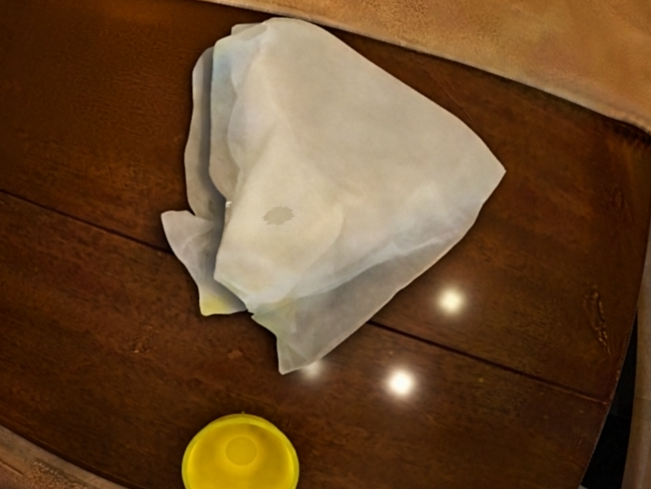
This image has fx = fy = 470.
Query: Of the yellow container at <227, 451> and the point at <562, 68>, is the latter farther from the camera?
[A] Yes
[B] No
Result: A
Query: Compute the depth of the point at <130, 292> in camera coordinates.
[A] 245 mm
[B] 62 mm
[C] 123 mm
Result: A
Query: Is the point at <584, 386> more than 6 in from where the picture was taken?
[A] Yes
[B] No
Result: A
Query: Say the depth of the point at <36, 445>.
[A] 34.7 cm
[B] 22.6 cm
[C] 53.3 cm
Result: B
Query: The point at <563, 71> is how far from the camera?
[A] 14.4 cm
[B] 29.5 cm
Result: B
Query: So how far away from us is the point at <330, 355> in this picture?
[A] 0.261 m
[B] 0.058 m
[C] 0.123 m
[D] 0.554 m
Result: A
